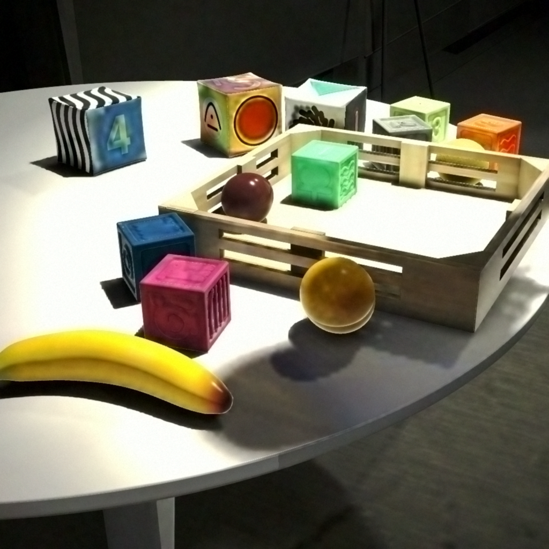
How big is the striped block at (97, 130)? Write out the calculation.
Actual size ≈ 10.6 cm
Endpoints: (55, 137), (142, 124)
Apparent size = √((142 − 55)² + (137 − 124)²) = 88 px
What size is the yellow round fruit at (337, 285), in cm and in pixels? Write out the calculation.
Actual size ≈ 5.8 cm
Endpoints: (337, 256), (337, 333)
Apparent size = 333 − 256 = 77 px
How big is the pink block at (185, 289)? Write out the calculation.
Actual size ≈ 7.3 cm
Endpoints: (179, 347), (190, 256)
Apparent size = √((190 − 179)² + (347 − 256)²) = 92 px
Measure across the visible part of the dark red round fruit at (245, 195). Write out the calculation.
Actual size ≈ 5.0 cm
Endpoints: (222, 190), (272, 201)
Apparent size = √((272 − 222)² + (201 − 190)²) = 51 px
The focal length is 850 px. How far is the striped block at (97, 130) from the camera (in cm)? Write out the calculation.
Depth = focal length × actual size ÷ apparent size = 850 × 10.6 ÷ 88 = 102.4 cm
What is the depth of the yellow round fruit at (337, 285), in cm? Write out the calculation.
Depth = focal length × actual size ÷ apparent size = 850 × 5.8 ÷ 77 = 64.0 cm
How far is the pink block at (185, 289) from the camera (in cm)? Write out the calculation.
Depth = focal length × actual size ÷ apparent size = 850 × 7.3 ÷ 92 = 67.4 cm
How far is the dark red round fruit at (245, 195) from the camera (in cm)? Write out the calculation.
Depth = focal length × actual size ÷ apparent size = 850 × 5.0 ÷ 51 = 83.3 cm
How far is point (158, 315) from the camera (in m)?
0.641
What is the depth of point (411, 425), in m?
1.754
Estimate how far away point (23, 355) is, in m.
0.591
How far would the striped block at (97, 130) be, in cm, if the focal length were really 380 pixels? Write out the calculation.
Depth = focal length × actual size ÷ apparent size = 380 × 10.6 ÷ 88 = 45.8 cm
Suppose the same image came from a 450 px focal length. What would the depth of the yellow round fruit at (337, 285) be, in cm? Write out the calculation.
Depth = focal length × actual size ÷ apparent size = 450 × 5.8 ÷ 77 = 33.9 cm
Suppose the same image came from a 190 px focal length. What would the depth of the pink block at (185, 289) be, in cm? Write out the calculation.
Depth = focal length × actual size ÷ apparent size = 190 × 7.3 ÷ 92 = 15.1 cm
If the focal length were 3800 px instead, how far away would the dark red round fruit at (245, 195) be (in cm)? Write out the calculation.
Depth = focal length × actual size ÷ apparent size = 3800 × 5.0 ÷ 51 = 372.5 cm
